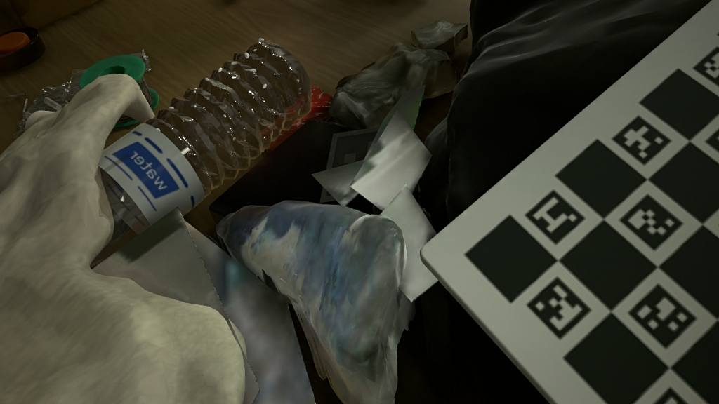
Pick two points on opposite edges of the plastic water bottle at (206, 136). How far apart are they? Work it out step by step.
Physical size ≈ 15.4 cm
Edges: (99, 214), (303, 66)
Size in the image = √((303 - 99)² + (214 - 66)²) = 252 px
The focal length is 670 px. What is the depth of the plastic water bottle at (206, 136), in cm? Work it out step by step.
Depth = focal length · physical size / size in the image = 670 · 15.4 / 252 = 40.9 cm
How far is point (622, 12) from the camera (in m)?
0.311
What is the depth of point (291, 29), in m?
0.556
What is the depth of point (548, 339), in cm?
19.4
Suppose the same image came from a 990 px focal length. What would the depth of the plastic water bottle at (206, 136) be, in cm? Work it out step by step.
Depth = focal length · physical size / size in the image = 990 · 15.4 / 252 = 60.5 cm
